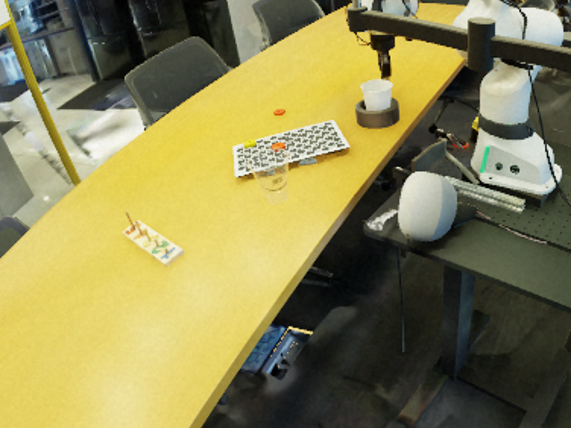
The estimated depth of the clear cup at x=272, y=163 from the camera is 108.9 cm.
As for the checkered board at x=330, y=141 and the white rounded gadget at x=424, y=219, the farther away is the checkered board.
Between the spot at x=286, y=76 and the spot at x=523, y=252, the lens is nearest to the spot at x=523, y=252.
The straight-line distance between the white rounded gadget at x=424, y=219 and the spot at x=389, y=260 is 142.5 cm.
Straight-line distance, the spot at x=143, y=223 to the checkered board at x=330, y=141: 52.1 cm.
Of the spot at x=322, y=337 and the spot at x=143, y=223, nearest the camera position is the spot at x=143, y=223.
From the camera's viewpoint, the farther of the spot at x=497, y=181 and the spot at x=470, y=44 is the spot at x=497, y=181.
